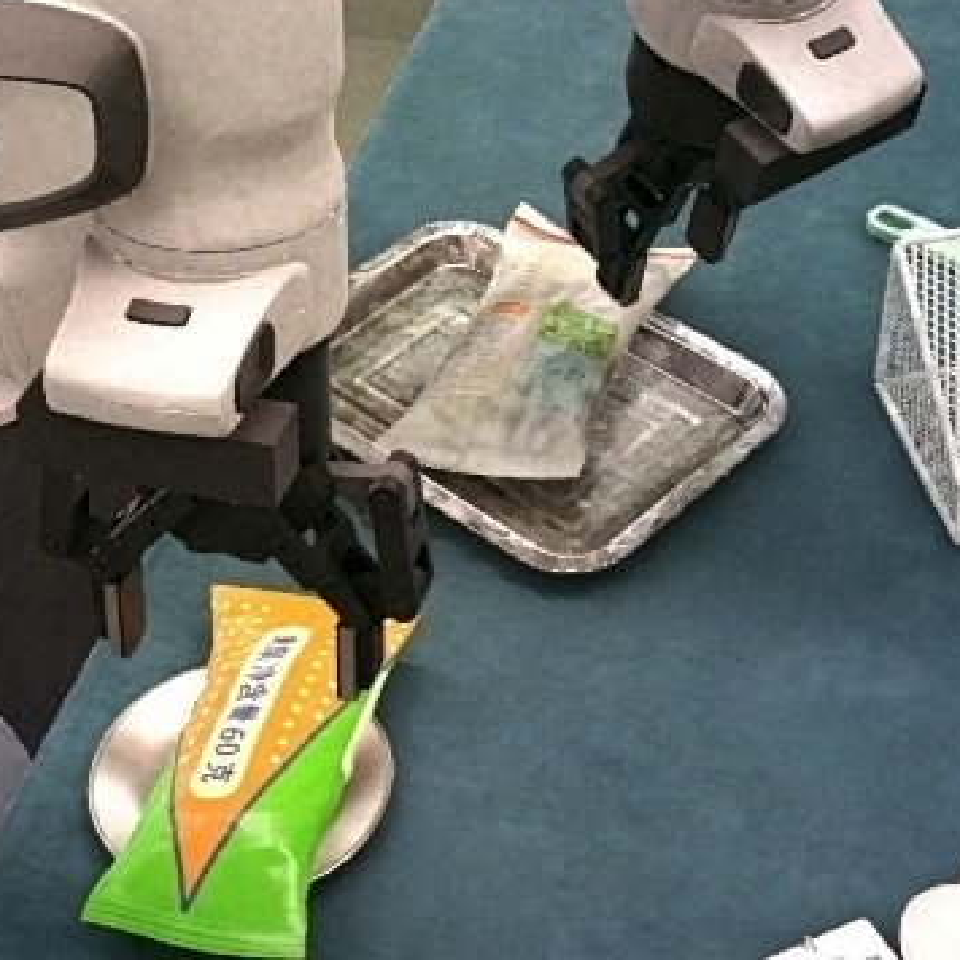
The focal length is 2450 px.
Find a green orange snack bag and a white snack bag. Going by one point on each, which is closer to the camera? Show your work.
Green orange snack bag: pixel (295, 759), depth ≈ 106.3 cm
White snack bag: pixel (508, 389), depth ≈ 124.5 cm
Comparison: 106.3 < 124.5
Closer: green orange snack bag
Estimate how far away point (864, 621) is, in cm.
115.3
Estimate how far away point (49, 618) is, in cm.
143.8
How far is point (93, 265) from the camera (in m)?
0.81
